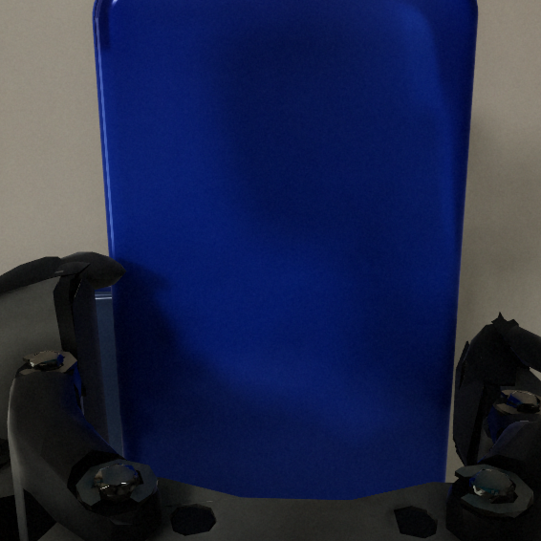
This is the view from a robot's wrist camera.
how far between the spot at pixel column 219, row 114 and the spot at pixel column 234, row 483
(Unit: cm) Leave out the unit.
8
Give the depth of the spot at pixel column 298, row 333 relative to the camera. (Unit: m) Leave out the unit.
0.15
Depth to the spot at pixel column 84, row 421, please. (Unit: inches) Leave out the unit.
3
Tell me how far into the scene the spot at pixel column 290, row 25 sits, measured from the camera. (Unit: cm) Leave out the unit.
13
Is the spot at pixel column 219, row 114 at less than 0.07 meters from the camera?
no
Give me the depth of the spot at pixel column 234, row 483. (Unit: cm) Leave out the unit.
16
